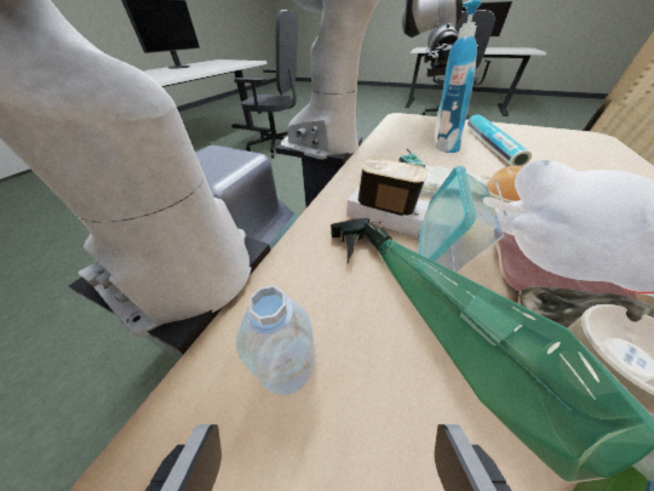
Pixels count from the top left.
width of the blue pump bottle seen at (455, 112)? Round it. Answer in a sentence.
It's about 7 cm across.
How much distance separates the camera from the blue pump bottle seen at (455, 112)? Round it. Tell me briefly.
Roughly 57 cm from the viewpoint.
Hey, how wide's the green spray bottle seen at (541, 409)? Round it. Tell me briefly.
About 9 cm across.
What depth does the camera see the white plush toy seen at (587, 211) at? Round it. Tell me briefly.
Close to 22 cm.
